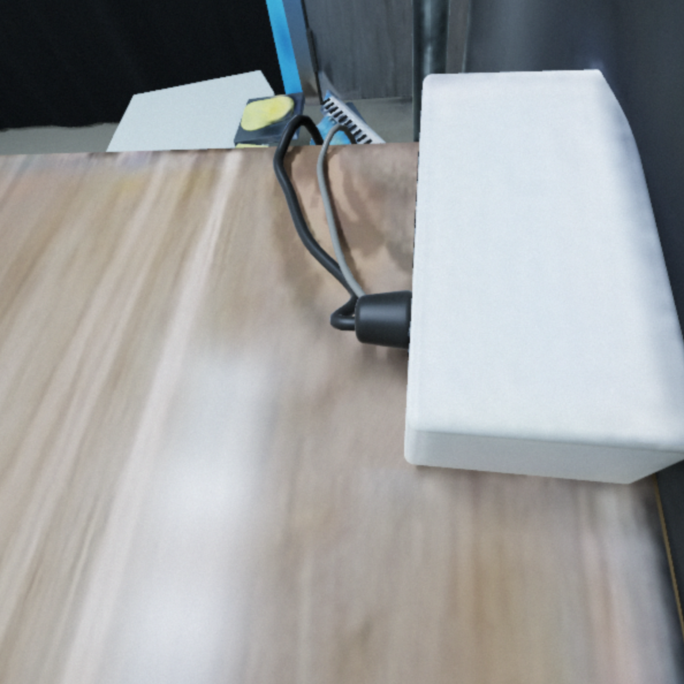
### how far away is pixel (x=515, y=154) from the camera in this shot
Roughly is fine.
16 centimeters

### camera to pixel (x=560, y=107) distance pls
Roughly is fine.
17 centimeters

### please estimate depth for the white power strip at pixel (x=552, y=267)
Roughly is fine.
14 centimeters

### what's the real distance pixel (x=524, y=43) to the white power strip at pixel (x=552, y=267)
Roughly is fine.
16 centimeters

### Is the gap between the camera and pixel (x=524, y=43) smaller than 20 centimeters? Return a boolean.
False

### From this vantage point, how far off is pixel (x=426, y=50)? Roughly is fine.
35 centimeters

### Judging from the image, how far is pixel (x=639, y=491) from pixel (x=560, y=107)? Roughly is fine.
13 centimeters

